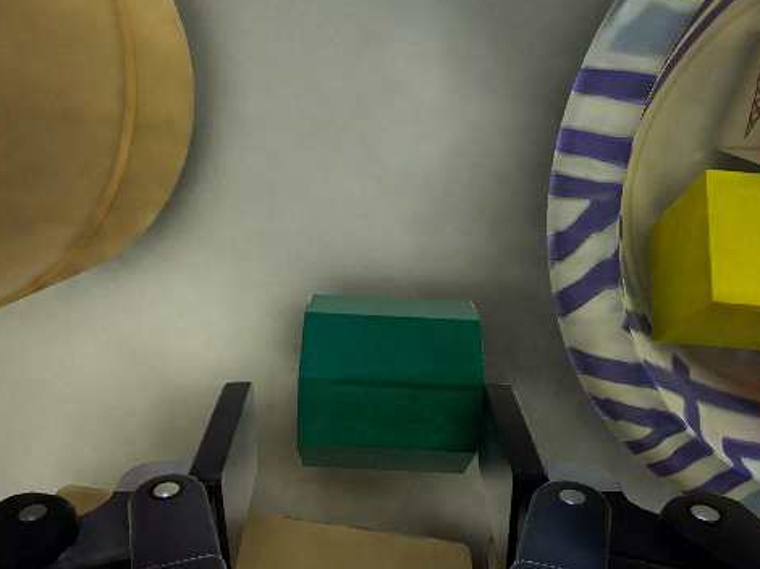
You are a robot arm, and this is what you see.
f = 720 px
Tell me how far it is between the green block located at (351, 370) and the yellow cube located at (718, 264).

7.6 cm

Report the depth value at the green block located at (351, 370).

15.1 cm

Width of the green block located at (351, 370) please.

3.9 cm

